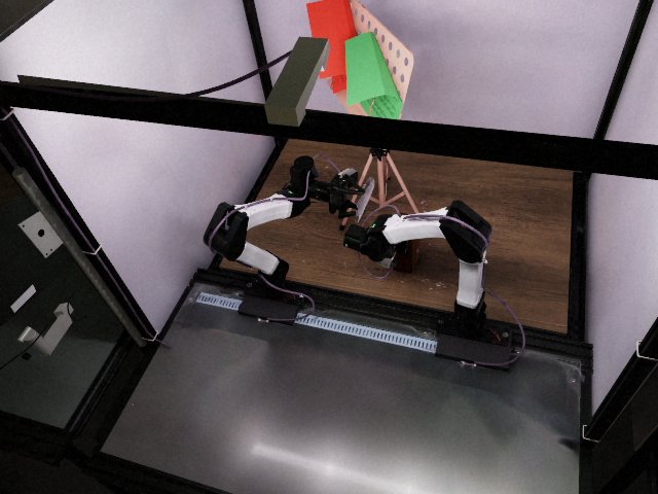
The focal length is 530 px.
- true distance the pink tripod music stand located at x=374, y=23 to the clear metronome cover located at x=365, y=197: 0.46 m
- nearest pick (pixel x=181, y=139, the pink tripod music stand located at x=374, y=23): the pink tripod music stand located at x=374, y=23
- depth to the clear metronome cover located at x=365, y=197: 1.50 m
